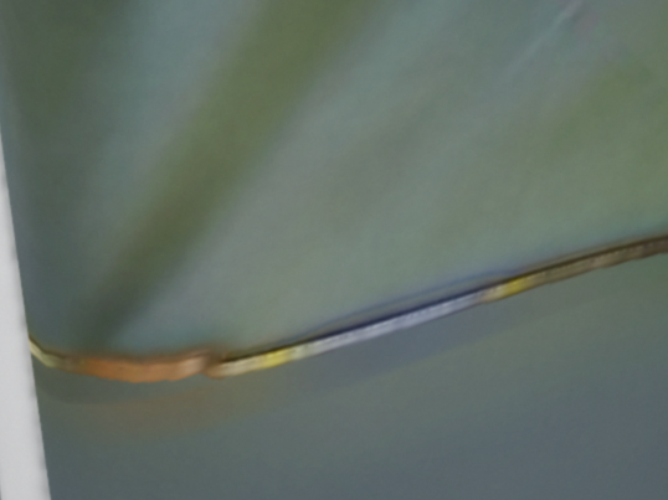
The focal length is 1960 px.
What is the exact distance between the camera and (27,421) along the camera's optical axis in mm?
907

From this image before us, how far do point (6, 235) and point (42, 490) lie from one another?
157 mm

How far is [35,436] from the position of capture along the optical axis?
91.7 centimetres

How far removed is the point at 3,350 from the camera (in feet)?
2.871

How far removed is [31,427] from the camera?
91.1 centimetres

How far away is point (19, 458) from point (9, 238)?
0.417 ft

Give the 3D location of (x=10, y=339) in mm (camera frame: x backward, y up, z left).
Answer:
(-873, -40, 144)

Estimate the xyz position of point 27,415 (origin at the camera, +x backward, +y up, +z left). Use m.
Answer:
(-0.905, -0.076, 0.141)

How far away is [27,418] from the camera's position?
90.6cm

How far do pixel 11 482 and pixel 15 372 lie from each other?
6.9cm

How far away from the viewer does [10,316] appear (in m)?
0.865

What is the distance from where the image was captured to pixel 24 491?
932 millimetres

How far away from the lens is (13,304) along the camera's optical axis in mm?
863

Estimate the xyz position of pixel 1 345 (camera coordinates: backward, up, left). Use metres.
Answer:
(-0.873, -0.043, 0.148)

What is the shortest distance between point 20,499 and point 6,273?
0.138m

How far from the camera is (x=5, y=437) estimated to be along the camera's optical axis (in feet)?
2.982

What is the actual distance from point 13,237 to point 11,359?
64mm
